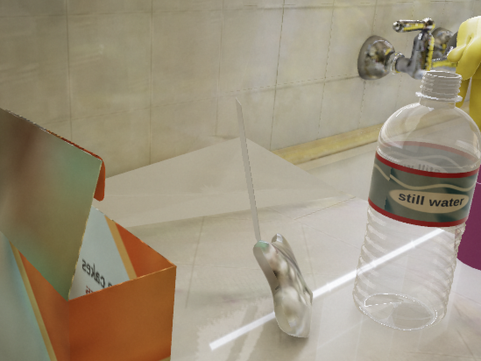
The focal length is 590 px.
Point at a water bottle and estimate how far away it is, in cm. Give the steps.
Location: (420, 187)
Endpoints: (393, 330), (439, 101)
Apparent span = sqrt((439 - 393)^2 + (330 - 101)^2) = 234 px
Real span: about 17.4 cm
Depth = focal length * real span / apparent span = 590 * 17.4 / 234 = 43.9 cm
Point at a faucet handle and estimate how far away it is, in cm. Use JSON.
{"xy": [416, 24], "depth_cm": 85.7}
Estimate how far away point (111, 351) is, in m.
0.274
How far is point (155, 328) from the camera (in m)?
0.287
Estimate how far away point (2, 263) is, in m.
0.315
